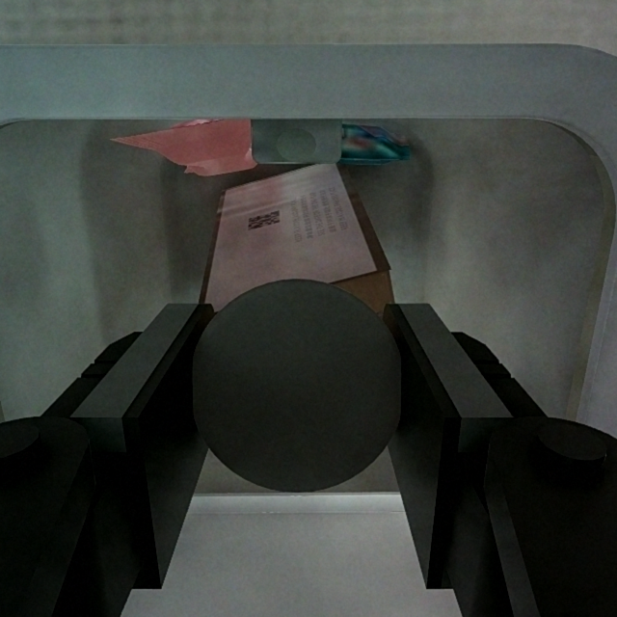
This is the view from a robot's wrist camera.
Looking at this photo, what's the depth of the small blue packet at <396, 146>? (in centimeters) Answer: About 22.4cm.
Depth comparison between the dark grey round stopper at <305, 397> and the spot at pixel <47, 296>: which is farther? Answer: The spot at pixel <47, 296>.
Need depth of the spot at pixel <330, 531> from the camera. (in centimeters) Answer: About 13.1cm.
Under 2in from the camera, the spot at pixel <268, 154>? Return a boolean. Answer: False
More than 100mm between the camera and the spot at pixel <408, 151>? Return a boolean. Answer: True
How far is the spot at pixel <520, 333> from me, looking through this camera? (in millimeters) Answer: About 144mm.
